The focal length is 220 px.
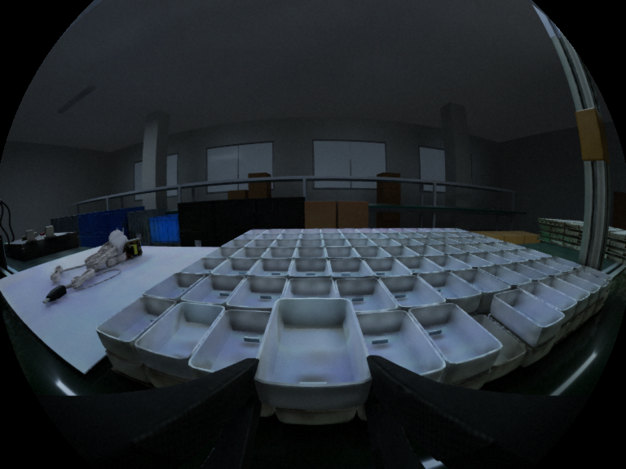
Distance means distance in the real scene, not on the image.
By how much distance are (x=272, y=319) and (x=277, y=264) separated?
165 mm

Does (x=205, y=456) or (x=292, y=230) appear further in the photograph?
(x=292, y=230)

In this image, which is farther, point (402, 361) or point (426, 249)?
point (426, 249)

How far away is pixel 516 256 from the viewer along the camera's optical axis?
0.22 metres

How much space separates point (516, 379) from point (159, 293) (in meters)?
0.29

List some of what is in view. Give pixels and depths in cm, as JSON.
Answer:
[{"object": "rectangular container", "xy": [321, 339], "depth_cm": 10.0}, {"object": "white container", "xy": [526, 310], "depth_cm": 11.3}]

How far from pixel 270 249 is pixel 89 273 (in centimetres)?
30.4

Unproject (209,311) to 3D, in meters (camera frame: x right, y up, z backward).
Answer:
(-0.072, -0.053, -0.136)

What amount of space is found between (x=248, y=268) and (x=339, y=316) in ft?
0.56

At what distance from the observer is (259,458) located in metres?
0.06

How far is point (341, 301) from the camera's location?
0.361 ft

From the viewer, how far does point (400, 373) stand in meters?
0.05

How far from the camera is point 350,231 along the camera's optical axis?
489mm

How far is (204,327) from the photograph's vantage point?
13.3cm

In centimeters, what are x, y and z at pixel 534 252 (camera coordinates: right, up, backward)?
(37.2, -3.1, -23.7)

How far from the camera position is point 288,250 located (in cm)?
31.3

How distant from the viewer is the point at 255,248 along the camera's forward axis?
0.31 m

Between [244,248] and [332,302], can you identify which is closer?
[332,302]
